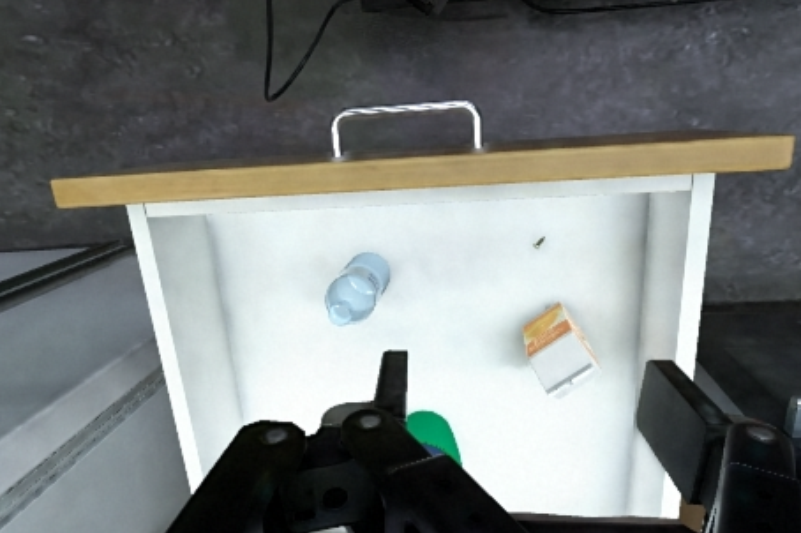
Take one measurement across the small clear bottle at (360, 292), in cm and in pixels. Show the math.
Physical span: about 3.4 cm
Opposite edges: (339, 275), (375, 305)
Span in pixels = sqrt((375 - 339)^2 + (305 - 275)^2) = 47 px
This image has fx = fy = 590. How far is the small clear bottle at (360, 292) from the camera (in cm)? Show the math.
Distance from the camera = focal length * physical span / span in pixels = 590 * 3.4 / 47 = 42.7 cm
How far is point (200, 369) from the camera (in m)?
0.489
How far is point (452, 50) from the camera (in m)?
1.089
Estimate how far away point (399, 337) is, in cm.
52.7
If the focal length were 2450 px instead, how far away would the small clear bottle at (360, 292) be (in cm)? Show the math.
Distance from the camera = focal length * physical span / span in pixels = 2450 * 3.4 / 47 = 177.2 cm
